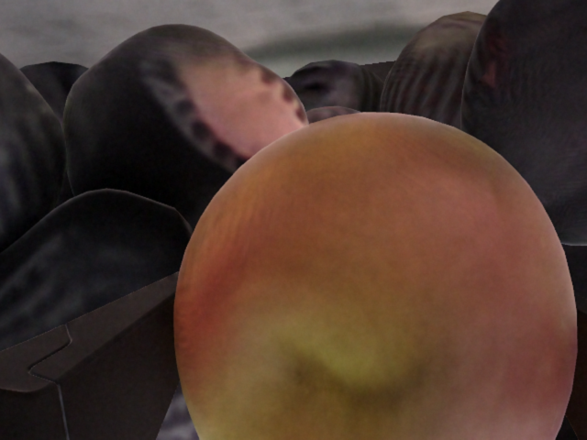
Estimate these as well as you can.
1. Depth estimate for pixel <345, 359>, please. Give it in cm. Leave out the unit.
6.7
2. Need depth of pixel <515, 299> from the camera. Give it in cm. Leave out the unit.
6.6
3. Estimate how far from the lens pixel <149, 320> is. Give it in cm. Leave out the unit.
8.4
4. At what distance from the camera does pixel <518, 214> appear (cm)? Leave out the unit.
7.4
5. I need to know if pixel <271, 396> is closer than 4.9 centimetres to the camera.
nope
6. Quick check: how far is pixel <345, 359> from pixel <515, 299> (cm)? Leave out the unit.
2.5
